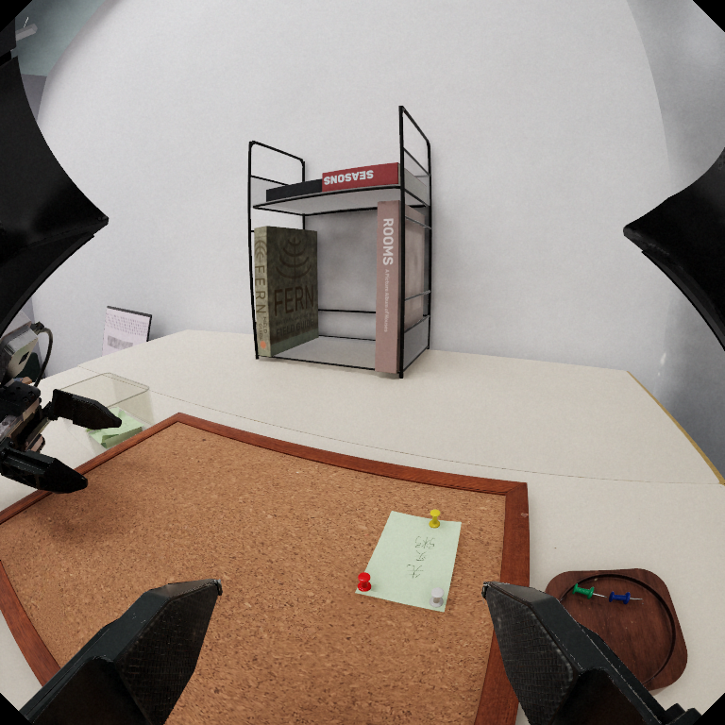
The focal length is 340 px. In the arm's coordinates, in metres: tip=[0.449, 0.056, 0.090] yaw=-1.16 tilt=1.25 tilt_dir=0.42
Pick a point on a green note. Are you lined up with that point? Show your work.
Green note: at (408, 564)
Where the gripper would land, going straight down: (357, 679)
Offset right in the picture ≈ 0.030 m
Offset up in the picture ≈ 0.075 m
Picture right, in the arm's axes = (cos(yaw), sin(yaw)) = (cos(-1.16), sin(-1.16)) = (0.399, -0.917)
Picture up, in the arm's axes = (-sin(yaw), cos(yaw)) = (0.917, 0.399)
Move = offset right * picture right + offset up * picture up = 0.030 * (0.399, -0.917) + 0.075 * (0.917, 0.399) = (0.081, 0.002) m
Target = tip + move = (0.449, 0.056) + (0.081, 0.002) = (0.530, 0.058) m
Length of the move = sqrt(0.081^2 + 0.002^2) = 0.081 m
Lined up (within 0.02 m)? 0.081 >= 0.02, so no
